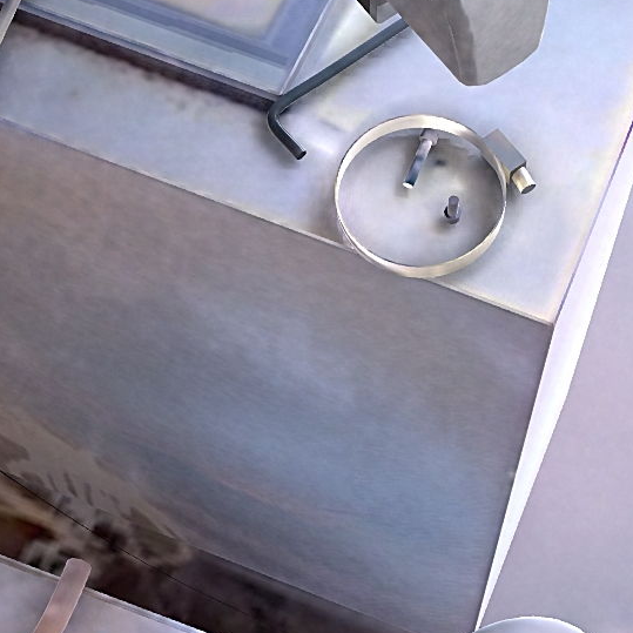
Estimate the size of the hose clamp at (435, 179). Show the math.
Actual size ≈ 8.3 cm
Edge pixels: (360, 255), (480, 135)
Apparent size = sqrt((480 - 360)^2 + (255 - 135)^2) = 170 px
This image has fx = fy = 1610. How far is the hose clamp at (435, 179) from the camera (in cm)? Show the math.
Depth = focal length * actual size / apparent size = 1610 * 8.3 / 170 = 78.6 cm
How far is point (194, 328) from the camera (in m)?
0.92
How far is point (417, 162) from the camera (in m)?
0.76
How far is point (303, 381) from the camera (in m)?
0.93
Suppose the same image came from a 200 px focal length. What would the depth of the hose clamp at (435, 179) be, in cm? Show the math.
Depth = focal length * actual size / apparent size = 200 * 8.3 / 170 = 9.8 cm
